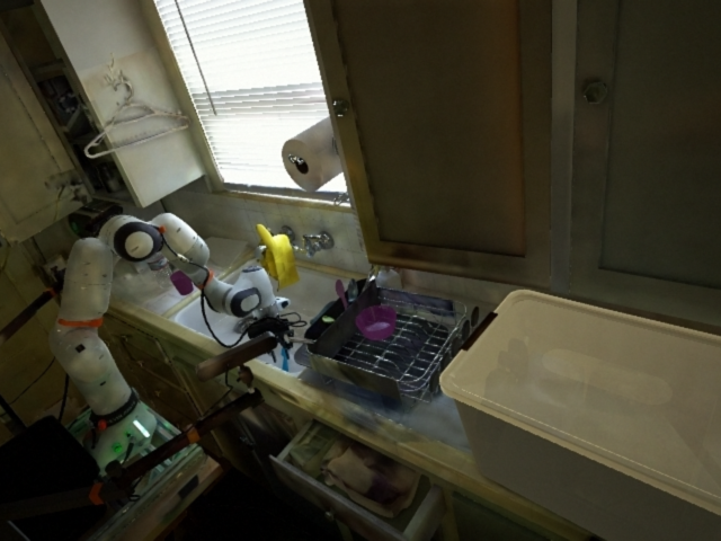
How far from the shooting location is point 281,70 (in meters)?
1.488

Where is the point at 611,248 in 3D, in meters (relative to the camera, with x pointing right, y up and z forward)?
(0.422, 0.037, 0.848)

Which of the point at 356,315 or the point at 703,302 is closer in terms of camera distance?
the point at 703,302

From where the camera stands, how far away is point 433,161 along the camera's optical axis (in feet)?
3.076

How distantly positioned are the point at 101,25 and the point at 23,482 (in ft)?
4.771

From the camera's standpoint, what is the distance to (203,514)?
165.4cm

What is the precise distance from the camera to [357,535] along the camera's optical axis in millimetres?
1648

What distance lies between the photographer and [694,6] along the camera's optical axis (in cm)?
61.5

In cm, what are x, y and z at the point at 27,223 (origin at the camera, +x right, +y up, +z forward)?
(-133.3, 18.7, 188.2)

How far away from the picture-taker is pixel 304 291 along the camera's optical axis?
1.991 meters

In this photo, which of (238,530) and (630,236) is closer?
(630,236)

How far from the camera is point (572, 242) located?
0.875m

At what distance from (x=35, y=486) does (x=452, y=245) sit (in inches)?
45.60

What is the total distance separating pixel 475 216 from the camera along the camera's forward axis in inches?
37.76

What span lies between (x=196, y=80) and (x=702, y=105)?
1590 millimetres

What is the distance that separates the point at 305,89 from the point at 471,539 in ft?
4.232
